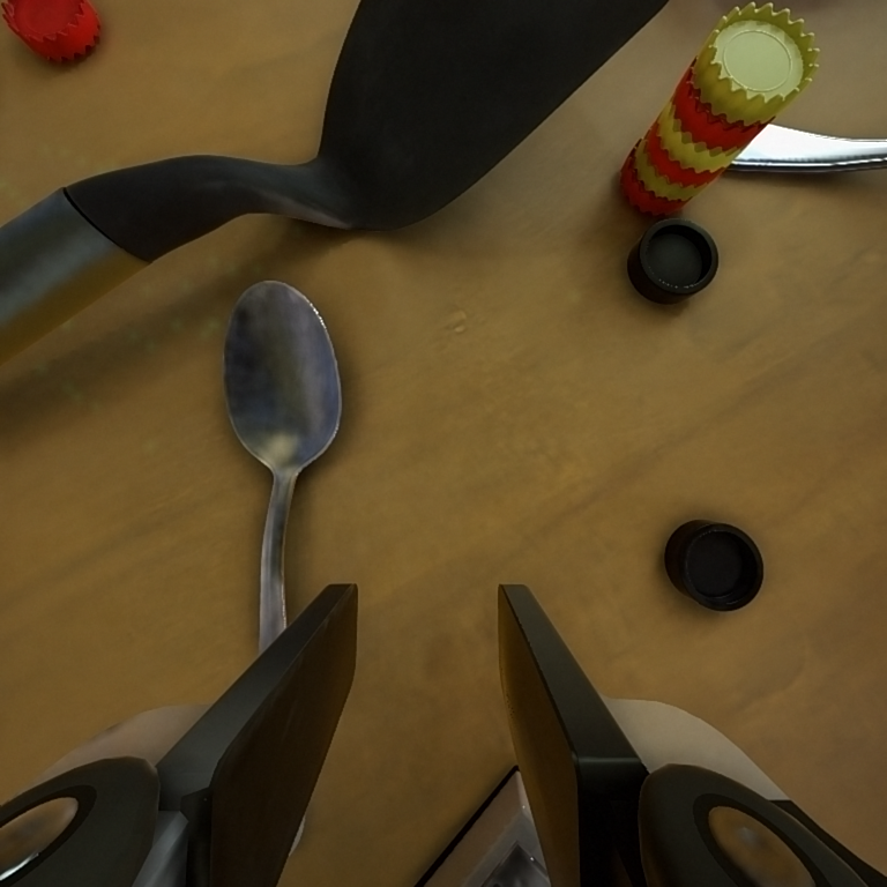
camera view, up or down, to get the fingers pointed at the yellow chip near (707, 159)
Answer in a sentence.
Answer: Seen from the hand camera, aiming at the yellow chip near (707, 159) calls for a shift up.
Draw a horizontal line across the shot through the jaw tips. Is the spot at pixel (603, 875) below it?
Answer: Yes.
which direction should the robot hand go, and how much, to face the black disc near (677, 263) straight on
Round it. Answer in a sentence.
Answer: To center the black disc near (677, 263) on the tool axis, the gripper moves 10 centimetres right and 12 centimetres up.
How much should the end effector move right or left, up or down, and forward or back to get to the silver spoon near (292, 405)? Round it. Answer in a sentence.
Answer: Getting the fingertips onto the silver spoon near (292, 405) requires moving 5 centimetres left, 6 centimetres up and 3 centimetres forward.
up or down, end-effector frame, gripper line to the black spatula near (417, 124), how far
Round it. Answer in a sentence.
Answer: The up/down move of the end effector in its own frame that lines it up with the black spatula near (417, 124) is 16 centimetres up.
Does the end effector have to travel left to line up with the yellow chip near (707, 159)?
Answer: No.
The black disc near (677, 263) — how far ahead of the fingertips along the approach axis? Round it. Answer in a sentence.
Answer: The gripper's remaining advance to be level with the black disc near (677, 263) is 3 centimetres.
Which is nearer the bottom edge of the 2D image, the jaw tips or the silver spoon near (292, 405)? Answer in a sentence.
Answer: The jaw tips are closer to the bottom edge than the silver spoon near (292, 405).
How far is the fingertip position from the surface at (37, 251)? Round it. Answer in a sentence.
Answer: The gap between the jaw tips and the surface at (37, 251) is about 15 centimetres.
